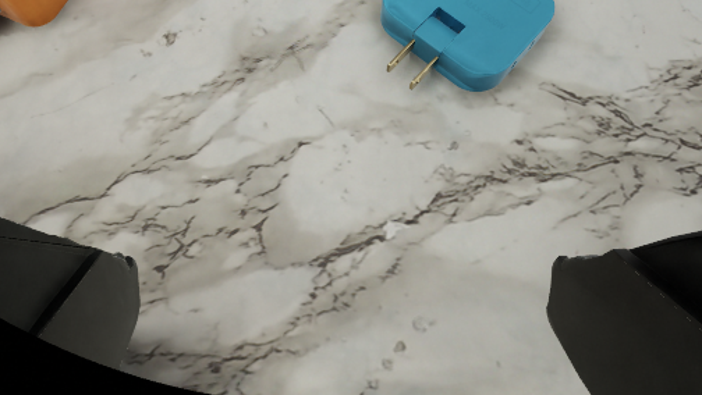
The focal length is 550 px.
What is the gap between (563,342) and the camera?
111 millimetres

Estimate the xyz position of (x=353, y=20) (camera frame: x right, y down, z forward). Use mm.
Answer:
(1, -83, 250)

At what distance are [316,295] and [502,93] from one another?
0.118 metres

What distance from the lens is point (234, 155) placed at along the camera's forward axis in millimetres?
231

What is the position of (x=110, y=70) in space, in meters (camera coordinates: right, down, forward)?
(-0.109, -0.058, 0.241)

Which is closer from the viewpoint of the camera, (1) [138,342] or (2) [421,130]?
(1) [138,342]

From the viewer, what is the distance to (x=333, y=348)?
0.211 m

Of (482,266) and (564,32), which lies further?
(564,32)

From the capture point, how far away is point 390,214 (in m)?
0.226

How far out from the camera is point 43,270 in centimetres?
7.5

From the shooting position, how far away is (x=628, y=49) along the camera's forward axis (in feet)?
0.815

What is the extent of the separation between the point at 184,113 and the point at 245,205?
0.051m

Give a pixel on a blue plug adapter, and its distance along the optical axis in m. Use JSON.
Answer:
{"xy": [470, 13], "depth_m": 0.233}

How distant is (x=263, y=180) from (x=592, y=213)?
134 mm

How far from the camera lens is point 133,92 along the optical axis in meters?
0.239

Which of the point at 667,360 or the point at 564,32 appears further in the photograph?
the point at 564,32

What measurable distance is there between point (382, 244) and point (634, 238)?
100 millimetres

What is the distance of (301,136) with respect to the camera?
23.4 cm
